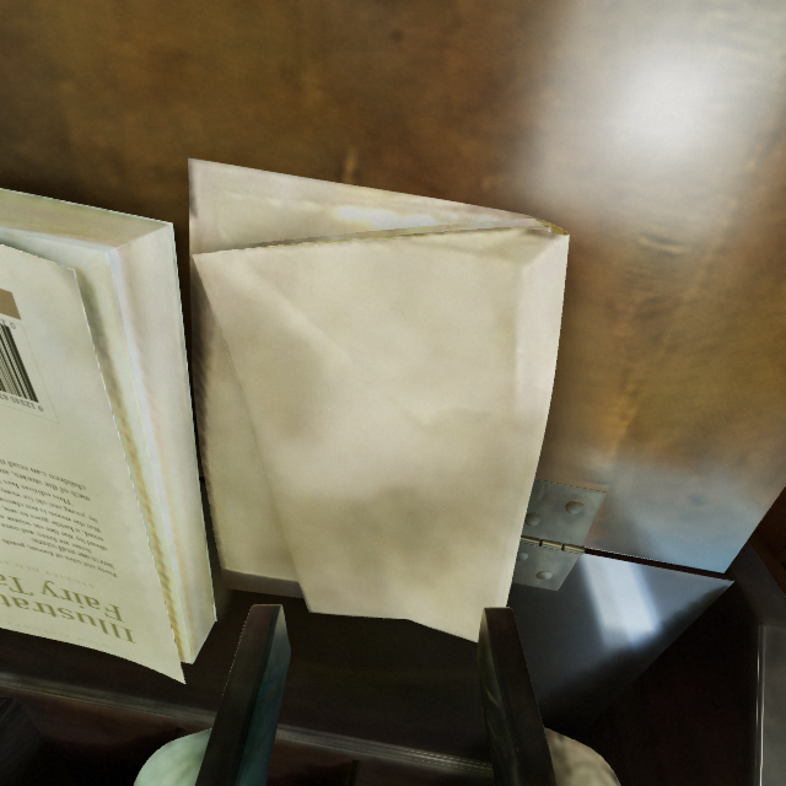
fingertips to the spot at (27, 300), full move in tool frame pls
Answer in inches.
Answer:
left by 3.1, up by 2.9 and forward by 1.1
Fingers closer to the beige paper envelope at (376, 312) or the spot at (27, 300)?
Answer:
beige paper envelope
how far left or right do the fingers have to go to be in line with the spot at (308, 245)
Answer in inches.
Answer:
left by 0.7
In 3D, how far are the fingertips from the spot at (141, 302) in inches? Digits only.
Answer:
4.0
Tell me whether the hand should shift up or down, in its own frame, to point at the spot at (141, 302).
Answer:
up
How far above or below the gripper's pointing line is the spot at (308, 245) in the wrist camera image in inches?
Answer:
up by 3.2
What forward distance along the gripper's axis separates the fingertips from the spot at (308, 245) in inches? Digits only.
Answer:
1.9
